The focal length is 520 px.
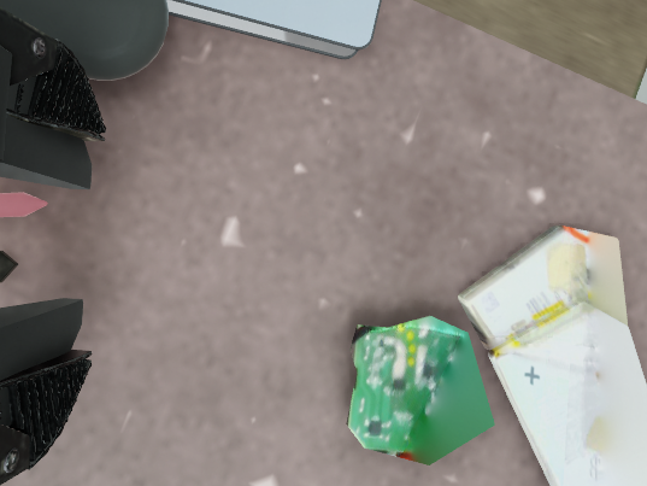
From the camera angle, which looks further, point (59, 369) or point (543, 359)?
point (543, 359)

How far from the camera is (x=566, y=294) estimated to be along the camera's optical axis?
0.236 m

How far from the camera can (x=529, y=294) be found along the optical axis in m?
0.233

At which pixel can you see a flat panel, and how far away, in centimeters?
(181, 13), 21.2 centimeters

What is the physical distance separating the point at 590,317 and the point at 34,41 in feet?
0.756

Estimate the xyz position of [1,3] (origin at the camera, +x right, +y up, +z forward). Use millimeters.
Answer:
(-119, 89, 178)

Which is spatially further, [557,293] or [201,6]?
[557,293]

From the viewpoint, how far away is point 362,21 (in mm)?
224

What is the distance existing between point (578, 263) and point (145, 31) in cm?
20.4

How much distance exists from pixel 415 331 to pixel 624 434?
3.97 inches

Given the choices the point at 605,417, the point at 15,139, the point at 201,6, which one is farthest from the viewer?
the point at 605,417

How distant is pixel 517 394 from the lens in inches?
8.96

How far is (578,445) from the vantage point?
232 millimetres

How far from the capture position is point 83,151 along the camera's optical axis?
0.561ft

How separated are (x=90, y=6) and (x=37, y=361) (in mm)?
128

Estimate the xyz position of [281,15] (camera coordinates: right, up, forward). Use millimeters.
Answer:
(-18, 98, 218)

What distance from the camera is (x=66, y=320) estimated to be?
0.165 metres

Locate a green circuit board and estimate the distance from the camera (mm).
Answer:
(390, 404), 214 mm

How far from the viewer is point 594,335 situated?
0.233 meters
